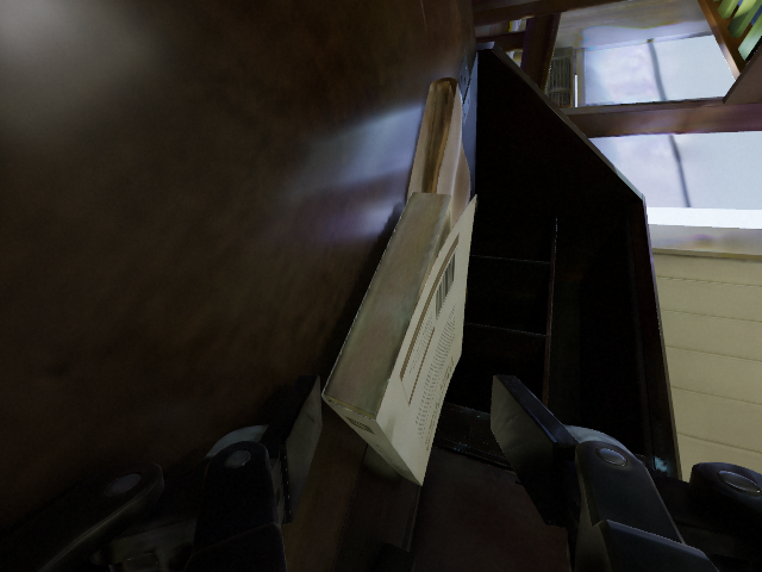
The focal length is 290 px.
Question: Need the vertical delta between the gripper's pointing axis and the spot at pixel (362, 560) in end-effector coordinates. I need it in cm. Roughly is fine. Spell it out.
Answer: down fourteen centimetres

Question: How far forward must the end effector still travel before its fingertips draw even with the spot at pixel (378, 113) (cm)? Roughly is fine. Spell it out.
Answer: six centimetres

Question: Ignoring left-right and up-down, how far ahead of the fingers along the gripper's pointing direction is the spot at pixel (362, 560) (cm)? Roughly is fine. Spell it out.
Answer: five centimetres

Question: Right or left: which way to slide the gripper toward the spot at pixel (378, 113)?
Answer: left

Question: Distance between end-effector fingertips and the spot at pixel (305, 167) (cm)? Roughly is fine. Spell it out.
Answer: nine centimetres

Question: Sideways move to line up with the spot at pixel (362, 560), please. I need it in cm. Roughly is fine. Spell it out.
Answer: left two centimetres

